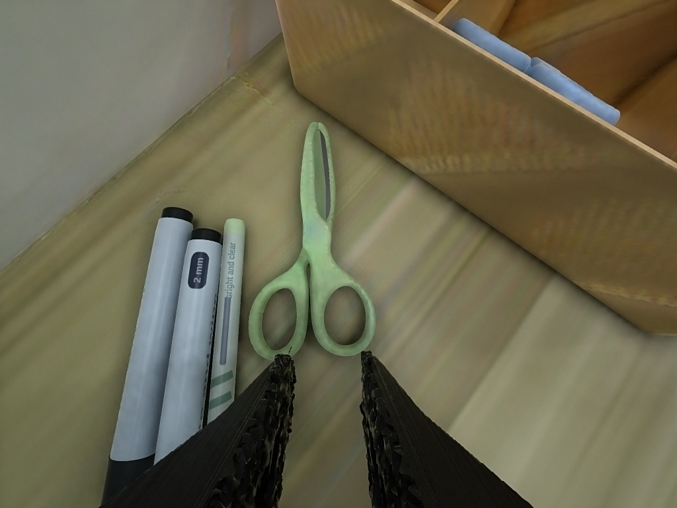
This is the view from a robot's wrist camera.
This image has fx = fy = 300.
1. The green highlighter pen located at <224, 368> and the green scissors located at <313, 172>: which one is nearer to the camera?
The green highlighter pen.
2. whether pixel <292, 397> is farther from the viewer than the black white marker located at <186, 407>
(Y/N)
N.
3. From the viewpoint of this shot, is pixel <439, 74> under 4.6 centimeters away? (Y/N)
N.
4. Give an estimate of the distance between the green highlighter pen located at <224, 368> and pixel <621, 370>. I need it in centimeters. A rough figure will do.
About 19 centimeters.
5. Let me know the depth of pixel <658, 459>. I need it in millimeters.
About 134 millimeters.
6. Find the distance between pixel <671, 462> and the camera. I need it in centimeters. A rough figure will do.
About 13 centimeters.
